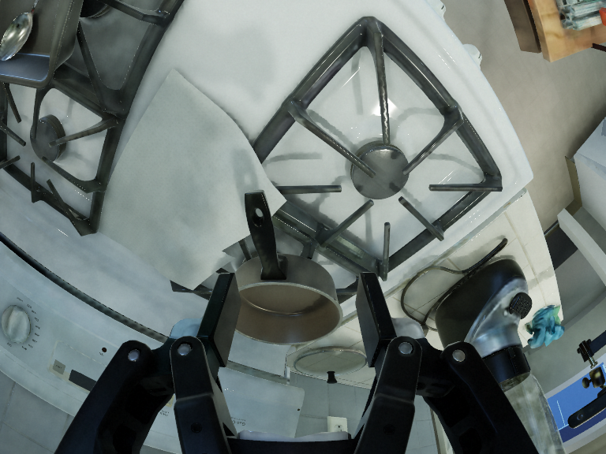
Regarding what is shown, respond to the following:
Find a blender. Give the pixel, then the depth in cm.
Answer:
[495, 319], 32.4 cm

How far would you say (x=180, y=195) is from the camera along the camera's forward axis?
0.975ft

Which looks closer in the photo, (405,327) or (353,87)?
(405,327)

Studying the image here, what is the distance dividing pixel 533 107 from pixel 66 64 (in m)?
1.786

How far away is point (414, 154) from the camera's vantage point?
300mm

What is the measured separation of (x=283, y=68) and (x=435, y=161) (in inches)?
8.47

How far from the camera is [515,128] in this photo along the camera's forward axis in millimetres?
1060

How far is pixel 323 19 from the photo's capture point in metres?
0.184

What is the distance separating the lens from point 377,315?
0.297 ft

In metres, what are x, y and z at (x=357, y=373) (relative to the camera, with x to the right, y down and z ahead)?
(0.144, 0.391, 0.629)

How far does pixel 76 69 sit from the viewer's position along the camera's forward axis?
18.9cm

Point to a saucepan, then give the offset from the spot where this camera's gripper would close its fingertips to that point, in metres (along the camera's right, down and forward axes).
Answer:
[274,306], offset (-0.042, 0.097, 0.277)

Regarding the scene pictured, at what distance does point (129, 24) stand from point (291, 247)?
14.75 inches

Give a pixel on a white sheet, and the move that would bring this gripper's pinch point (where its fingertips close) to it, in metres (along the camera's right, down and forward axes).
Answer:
(182,197), offset (-0.142, -0.062, 0.174)

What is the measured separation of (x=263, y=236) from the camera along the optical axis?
0.786 feet

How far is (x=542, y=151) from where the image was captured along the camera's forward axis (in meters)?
1.120

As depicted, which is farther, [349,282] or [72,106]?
[349,282]

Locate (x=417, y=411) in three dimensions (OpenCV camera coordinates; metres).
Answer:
(0.437, 0.704, 0.778)

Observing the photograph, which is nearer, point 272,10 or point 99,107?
point 272,10

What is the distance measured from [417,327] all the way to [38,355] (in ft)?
1.451

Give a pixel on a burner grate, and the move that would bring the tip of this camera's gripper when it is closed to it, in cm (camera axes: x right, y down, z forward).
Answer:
(366,28), offset (5.7, -19.5, 5.6)
